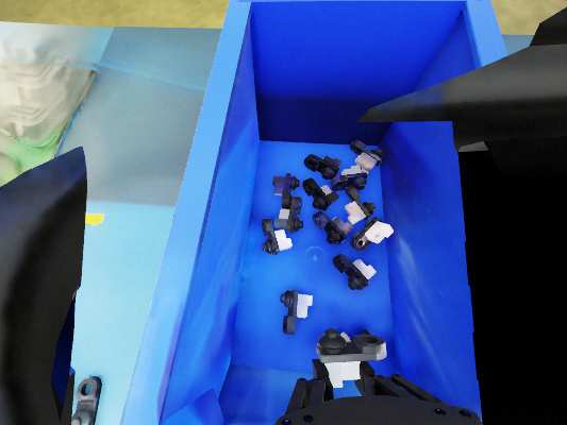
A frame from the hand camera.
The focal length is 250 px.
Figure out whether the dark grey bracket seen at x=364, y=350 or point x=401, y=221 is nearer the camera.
The dark grey bracket seen at x=364, y=350.
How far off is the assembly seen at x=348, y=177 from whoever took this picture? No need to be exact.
32 cm.
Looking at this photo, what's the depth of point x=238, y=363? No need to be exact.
26 cm.
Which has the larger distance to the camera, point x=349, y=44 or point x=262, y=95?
Point x=262, y=95.
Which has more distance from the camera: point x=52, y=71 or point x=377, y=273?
Point x=52, y=71.
